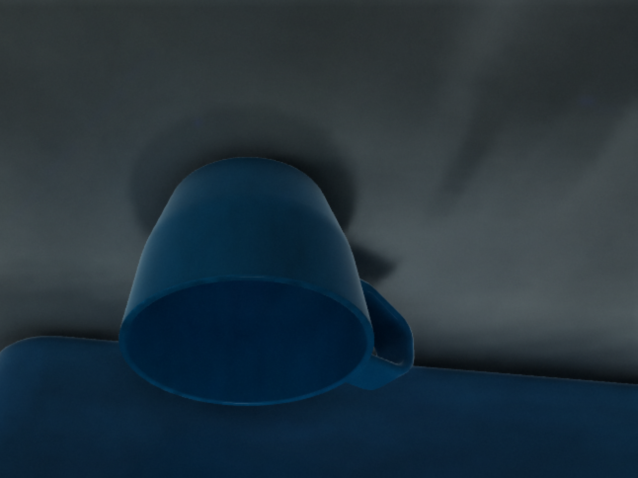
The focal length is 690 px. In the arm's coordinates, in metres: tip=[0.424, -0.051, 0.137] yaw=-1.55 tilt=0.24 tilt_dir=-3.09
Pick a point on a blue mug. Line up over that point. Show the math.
Blue mug: pixel (277, 318)
Spot straight below the gripper: (269, 185)
Gap right in the picture ≈ 0.002 m
Gap up in the picture ≈ -0.035 m
Picture right, in the arm's axes = (cos(yaw), sin(yaw)) = (cos(-1.55), sin(-1.55)) = (0.021, -1.000)
Picture up, in the arm's axes = (-sin(yaw), cos(yaw)) = (1.000, 0.021)
Move = gap right · picture right + gap up · picture up = 0.002 · (0.021, -1.000) + (-0.035) · (1.000, 0.021) = (-0.035, -0.003) m
Target = tip + move = (0.424, -0.051) + (-0.035, -0.003) = (0.389, -0.054) m
Distance to move = √((-0.035)² + (-0.003)²) = 0.035 m
Lined up before moving (within 0.02 m)? 0.035 ≥ 0.02, so no
